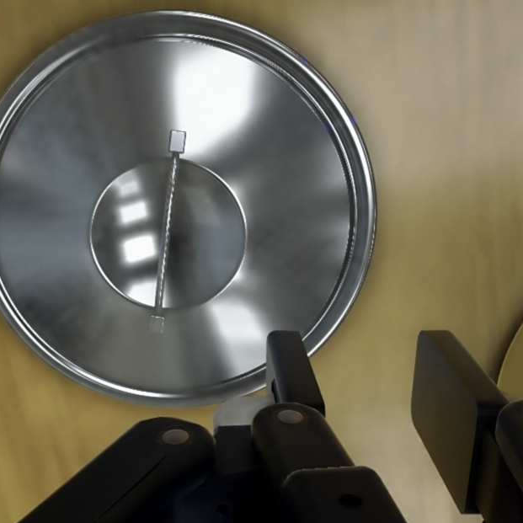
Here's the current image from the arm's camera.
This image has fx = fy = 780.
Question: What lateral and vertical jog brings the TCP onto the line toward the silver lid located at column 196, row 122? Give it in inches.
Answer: Depth aside, aligning with the silver lid needs a move of 1 inch left and 2 inches up.

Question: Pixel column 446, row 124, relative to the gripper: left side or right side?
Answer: Pixel column 446, row 124 lies to the gripper's right.

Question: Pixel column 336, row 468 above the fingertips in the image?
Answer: No.

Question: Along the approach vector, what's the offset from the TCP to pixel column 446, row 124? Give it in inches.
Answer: Moving straight along its axis, the tool tip reaches the level of pixel column 446, row 124 after 3 inches.

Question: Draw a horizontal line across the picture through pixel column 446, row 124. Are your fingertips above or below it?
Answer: The fingertips appear below pixel column 446, row 124 in the picture.

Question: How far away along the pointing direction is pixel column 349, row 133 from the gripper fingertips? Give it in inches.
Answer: For the fingertips to be even with pixel column 349, row 133, the arm must advance 3 inches.

